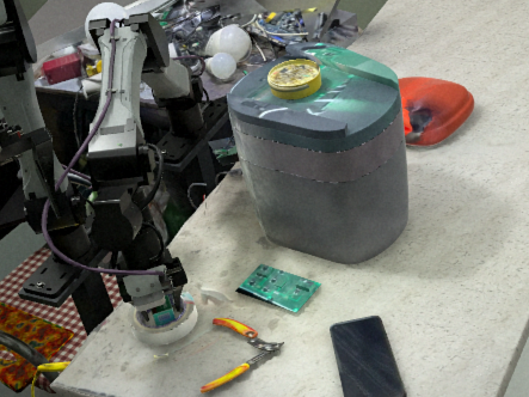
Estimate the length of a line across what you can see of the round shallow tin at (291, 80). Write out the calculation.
Real size ≈ 8.3 cm
Opposite edges: (267, 80), (321, 80)
Size in pixels = 321 - 267 = 54 px
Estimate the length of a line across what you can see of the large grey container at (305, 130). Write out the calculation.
Real size ≈ 34.1 cm
Opposite edges: (300, 43), (314, 255)
Size in pixels = sqrt((314 - 300)^2 + (255 - 43)^2) = 212 px
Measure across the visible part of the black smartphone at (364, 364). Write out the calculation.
Real size ≈ 8.2 cm
Opposite edges: (338, 371), (395, 357)
Size in pixels = sqrt((395 - 338)^2 + (371 - 357)^2) = 59 px
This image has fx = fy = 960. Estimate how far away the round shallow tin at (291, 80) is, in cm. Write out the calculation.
Depth = focal length * real size / size in pixels = 960 * 8.3 / 54 = 147.6 cm
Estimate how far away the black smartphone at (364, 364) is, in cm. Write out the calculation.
Depth = focal length * real size / size in pixels = 960 * 8.2 / 59 = 133.4 cm
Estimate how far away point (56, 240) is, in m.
1.539
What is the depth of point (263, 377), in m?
1.347
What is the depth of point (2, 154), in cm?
111.1
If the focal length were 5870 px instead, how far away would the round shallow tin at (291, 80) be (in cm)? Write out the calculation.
Depth = focal length * real size / size in pixels = 5870 * 8.3 / 54 = 902.2 cm
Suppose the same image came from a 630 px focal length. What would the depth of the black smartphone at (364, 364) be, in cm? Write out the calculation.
Depth = focal length * real size / size in pixels = 630 * 8.2 / 59 = 87.6 cm
